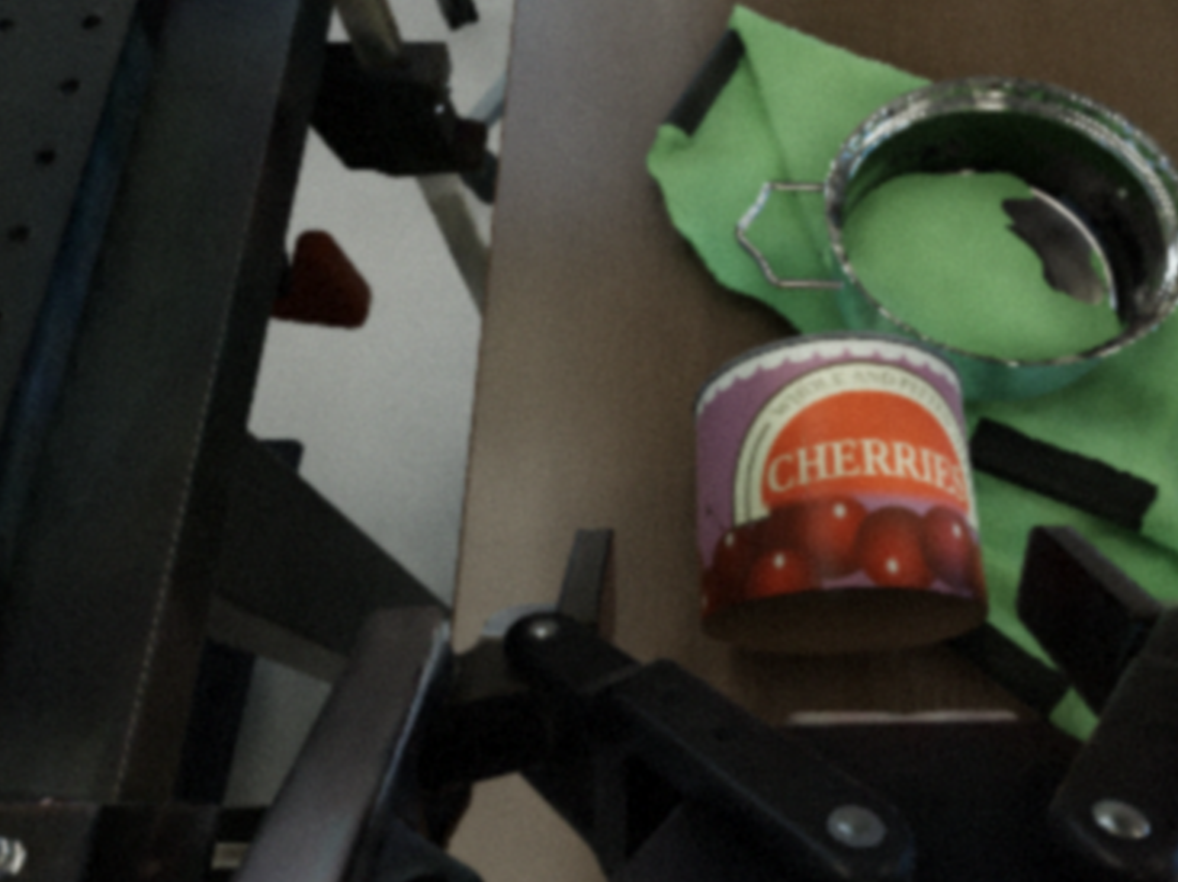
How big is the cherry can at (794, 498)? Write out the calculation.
Actual span ≈ 5.9 cm
Endpoints: (696, 502), (971, 491)
Apparent span = √((971 − 696)² + (502 − 491)²) = 275 px
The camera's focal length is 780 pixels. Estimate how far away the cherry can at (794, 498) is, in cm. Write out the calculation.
Distance = focal length × actual span / apparent span = 780 × 5.9 / 275 = 16.7 cm
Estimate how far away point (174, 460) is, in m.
0.184
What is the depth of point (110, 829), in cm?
12.4
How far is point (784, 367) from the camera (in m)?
0.165
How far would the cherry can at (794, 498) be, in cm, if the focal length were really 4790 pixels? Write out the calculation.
Distance = focal length × actual span / apparent span = 4790 × 5.9 / 275 = 102.8 cm
